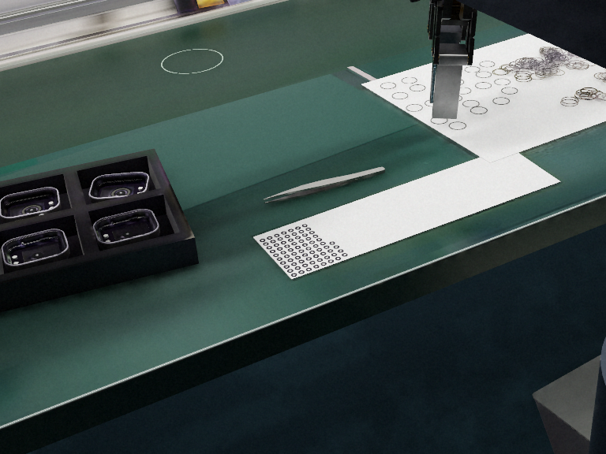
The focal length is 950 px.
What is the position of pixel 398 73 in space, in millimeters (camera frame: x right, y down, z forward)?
(108, -174, 1071)

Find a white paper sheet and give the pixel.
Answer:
(525, 128)

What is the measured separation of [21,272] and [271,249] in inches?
7.89

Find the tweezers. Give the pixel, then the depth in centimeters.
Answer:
[342,179], 87.2 centimeters

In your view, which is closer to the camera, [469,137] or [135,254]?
[135,254]

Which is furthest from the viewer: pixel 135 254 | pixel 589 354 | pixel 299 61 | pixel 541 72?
pixel 589 354

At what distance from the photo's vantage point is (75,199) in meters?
0.83

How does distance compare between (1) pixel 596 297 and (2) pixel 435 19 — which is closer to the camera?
(2) pixel 435 19

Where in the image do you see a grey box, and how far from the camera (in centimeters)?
[554,429], 112.2 centimeters

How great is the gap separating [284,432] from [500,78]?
32.77 inches

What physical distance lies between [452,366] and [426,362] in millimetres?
48

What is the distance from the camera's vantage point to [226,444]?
1.63 m

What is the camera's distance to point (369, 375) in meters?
1.75

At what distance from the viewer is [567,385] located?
1137 mm

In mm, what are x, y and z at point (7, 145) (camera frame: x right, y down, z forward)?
(-310, -86, 994)

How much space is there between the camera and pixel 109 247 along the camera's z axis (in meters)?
0.79

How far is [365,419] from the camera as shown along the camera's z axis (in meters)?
1.65

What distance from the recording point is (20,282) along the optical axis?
29.04 inches

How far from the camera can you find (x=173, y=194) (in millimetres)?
830

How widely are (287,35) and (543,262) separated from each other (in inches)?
40.00
